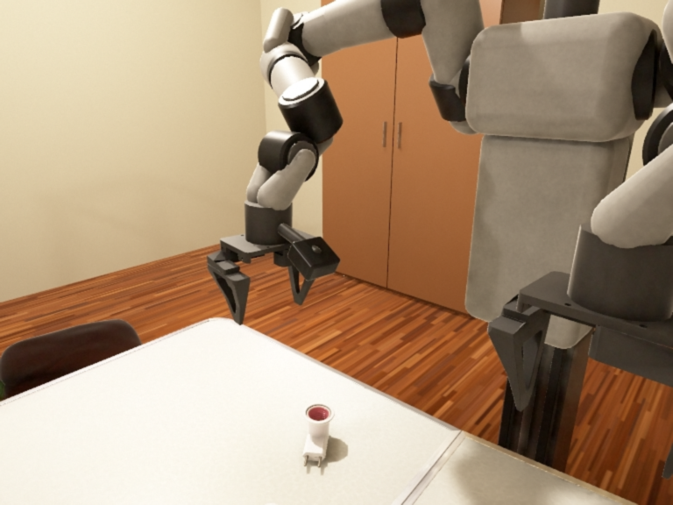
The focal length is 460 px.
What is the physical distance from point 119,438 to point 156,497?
0.14 metres

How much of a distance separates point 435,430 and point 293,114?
52.0 cm

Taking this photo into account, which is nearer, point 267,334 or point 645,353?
point 645,353

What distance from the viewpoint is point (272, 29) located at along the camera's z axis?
2.292 ft

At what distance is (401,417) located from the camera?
747 millimetres

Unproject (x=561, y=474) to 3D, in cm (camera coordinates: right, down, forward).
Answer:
(30.7, 30.3, 62.9)

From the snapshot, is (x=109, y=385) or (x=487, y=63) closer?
(x=487, y=63)

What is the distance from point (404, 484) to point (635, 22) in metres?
0.61

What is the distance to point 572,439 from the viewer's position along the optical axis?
5.485ft

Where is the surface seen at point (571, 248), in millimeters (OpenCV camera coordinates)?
(296, -5, 579)

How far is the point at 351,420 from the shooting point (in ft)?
2.42

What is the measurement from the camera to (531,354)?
34.8cm

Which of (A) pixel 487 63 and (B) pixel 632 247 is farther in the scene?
(A) pixel 487 63

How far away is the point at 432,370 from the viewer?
2.09 metres

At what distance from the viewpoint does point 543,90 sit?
0.53 m

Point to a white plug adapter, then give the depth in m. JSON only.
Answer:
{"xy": [316, 415], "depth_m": 0.702}

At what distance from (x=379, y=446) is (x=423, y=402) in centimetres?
126.1

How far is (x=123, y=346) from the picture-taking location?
2134mm
